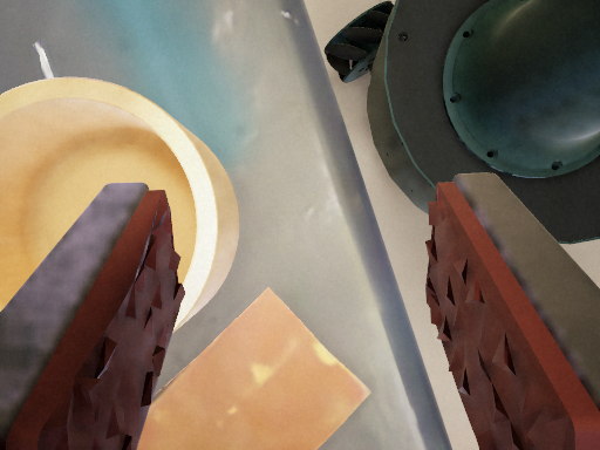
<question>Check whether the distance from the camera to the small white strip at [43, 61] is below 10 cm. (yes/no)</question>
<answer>No</answer>
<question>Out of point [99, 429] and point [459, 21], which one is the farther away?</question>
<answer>Point [459, 21]</answer>
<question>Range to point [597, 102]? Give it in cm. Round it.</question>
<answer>Approximately 55 cm</answer>
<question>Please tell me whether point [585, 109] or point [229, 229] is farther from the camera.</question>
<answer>Point [585, 109]</answer>
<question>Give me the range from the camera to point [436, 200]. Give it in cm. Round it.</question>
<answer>Approximately 7 cm</answer>
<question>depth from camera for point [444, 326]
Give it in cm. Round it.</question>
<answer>Approximately 7 cm</answer>
